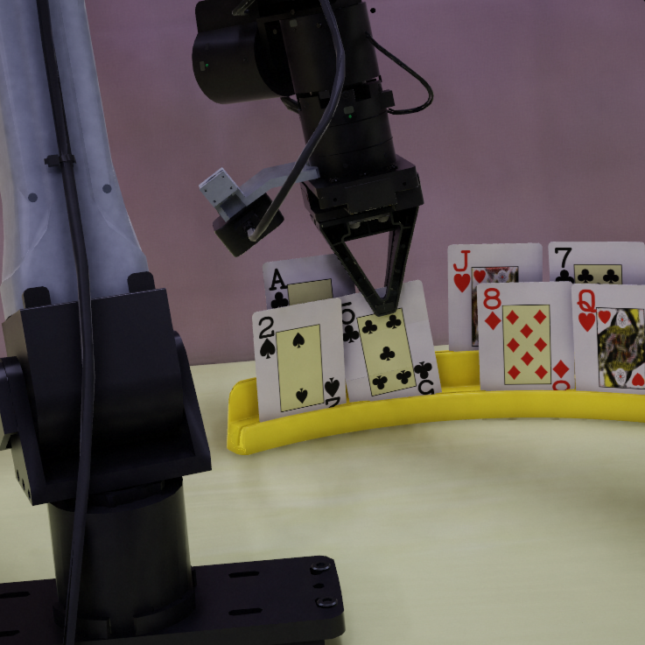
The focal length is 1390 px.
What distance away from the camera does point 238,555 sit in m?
0.767

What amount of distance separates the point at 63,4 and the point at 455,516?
0.362m

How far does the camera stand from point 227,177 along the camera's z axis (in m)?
0.882

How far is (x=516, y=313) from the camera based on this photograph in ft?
3.092

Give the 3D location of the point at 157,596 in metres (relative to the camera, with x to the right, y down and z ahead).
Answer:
(-0.074, 0.123, 0.623)

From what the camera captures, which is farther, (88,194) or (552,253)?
(552,253)

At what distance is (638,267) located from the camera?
0.919 m

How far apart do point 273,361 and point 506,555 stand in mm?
240

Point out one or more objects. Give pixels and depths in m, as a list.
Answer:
- yellow card rack (299, 427): 0.935 m

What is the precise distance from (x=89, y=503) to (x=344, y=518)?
0.225 m

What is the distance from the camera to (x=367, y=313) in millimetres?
943

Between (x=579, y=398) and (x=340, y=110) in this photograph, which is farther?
(x=579, y=398)

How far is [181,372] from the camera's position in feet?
2.094

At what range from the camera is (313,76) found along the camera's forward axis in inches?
34.63

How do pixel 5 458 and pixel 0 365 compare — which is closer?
pixel 0 365

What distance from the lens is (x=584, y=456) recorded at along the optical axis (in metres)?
0.878

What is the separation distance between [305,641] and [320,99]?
384mm

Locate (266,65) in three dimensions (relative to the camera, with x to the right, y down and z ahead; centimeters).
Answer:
(-3.7, -16.9, 91.3)
